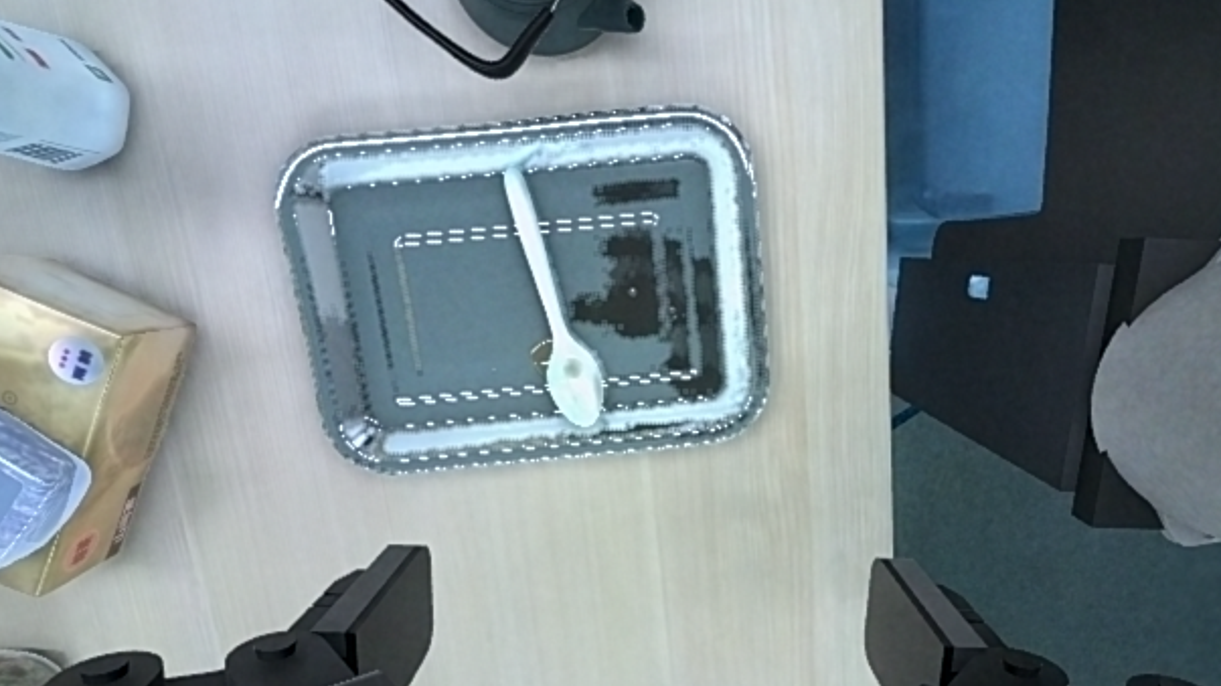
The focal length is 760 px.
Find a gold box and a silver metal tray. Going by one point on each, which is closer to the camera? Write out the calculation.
Gold box: at (43, 365), depth ≈ 37.1 cm
Silver metal tray: at (399, 284), depth ≈ 43.4 cm
Compare the depths: 37.1 < 43.4
Answer: gold box
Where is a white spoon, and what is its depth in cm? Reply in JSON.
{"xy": [580, 379], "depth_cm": 44.8}
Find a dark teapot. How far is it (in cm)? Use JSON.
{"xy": [521, 17], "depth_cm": 36.2}
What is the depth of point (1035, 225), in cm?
99.6
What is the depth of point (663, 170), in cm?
42.3
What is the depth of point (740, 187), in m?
0.41
